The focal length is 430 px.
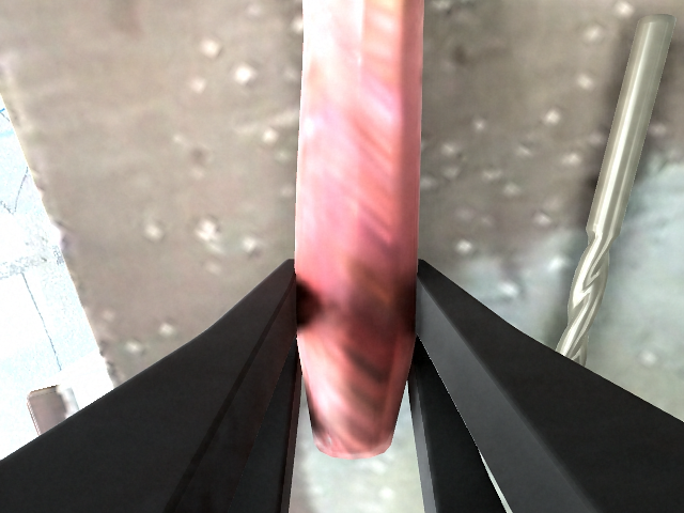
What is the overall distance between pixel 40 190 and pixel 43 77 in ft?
0.076

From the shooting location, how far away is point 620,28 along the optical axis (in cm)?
8.7

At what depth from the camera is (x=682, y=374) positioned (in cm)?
9.7

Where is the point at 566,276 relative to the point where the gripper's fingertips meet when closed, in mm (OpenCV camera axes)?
(47, -1, 9)

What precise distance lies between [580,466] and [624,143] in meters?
0.078

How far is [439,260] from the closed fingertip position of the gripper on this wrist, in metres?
0.021

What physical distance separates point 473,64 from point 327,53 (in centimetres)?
3.9

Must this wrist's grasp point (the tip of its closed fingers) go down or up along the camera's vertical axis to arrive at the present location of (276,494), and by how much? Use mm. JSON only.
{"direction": "down", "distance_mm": 29}

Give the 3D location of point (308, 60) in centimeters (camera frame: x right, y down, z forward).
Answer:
(-0.5, -3.1, 6.7)

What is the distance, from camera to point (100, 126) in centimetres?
9.0

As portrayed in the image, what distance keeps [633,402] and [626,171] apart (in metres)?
0.065

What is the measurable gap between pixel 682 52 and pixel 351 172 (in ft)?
0.255

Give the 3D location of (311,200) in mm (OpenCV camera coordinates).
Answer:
(-5, -9, 66)

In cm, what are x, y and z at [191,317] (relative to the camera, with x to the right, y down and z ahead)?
(-3.3, 1.4, 9.6)

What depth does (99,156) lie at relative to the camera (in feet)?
0.299

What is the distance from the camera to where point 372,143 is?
0.064 m

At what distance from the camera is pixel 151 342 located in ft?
0.318

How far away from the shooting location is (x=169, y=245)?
3.69 inches

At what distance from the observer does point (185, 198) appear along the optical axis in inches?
3.64

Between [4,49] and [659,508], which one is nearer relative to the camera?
[659,508]

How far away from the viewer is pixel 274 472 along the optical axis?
6.4 cm

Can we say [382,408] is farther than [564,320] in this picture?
No

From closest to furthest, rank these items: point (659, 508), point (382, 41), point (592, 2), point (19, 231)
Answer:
point (659, 508) → point (382, 41) → point (592, 2) → point (19, 231)

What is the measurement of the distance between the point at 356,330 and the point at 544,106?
0.206 ft

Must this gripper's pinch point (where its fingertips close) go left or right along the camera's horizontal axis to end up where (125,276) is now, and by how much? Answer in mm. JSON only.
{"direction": "left", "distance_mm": 50}

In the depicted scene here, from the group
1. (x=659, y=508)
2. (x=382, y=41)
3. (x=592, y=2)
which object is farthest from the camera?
(x=592, y=2)

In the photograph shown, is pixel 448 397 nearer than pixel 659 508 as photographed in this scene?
No
